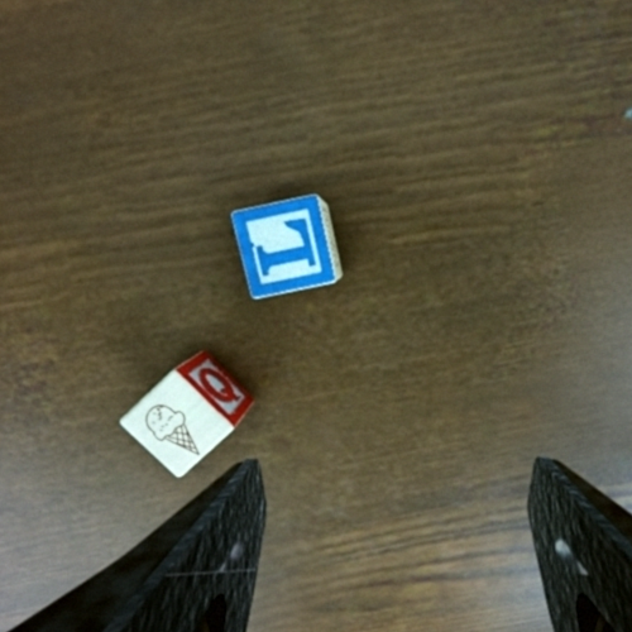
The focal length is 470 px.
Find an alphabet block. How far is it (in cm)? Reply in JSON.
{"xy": [272, 254], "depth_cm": 15.9}
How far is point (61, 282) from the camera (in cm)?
19.0
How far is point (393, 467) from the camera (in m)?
0.205
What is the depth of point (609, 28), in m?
0.176
